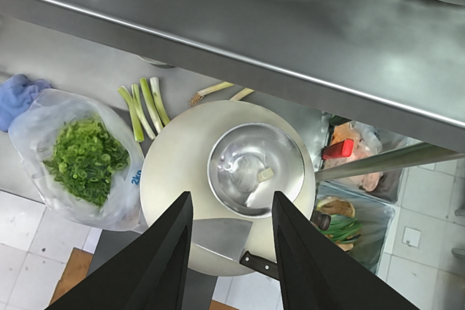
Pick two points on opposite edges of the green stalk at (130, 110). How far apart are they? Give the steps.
Real span ≈ 15.2 cm
Edges: (121, 85), (142, 141)
Span in the image = √((142 − 121)² + (141 − 85)²) = 60 px
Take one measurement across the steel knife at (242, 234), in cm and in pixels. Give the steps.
Real span ≈ 8.2 cm
Edges: (231, 260), (249, 221)
Span in the image = √((249 − 231)² + (260 − 221)²) = 43 px
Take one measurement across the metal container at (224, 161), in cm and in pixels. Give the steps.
Real span ≈ 17.5 cm
Edges: (214, 195), (296, 143)
Span in the image = √((296 − 214)² + (195 − 143)²) = 97 px
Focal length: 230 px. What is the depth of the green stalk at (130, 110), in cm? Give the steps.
Distance from the camera = focal length × real span ÷ span in the image = 230 × 15.2 ÷ 60 = 58.3 cm
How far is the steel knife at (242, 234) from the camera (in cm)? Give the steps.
Distance from the camera = focal length × real span ÷ span in the image = 230 × 8.2 ÷ 43 = 43.9 cm
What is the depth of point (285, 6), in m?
0.129
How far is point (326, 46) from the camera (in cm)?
12.6
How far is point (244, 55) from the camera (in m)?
0.124
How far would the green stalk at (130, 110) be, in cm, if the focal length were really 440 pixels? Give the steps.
Distance from the camera = focal length × real span ÷ span in the image = 440 × 15.2 ÷ 60 = 111.5 cm
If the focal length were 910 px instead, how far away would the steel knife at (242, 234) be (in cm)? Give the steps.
Distance from the camera = focal length × real span ÷ span in the image = 910 × 8.2 ÷ 43 = 173.5 cm
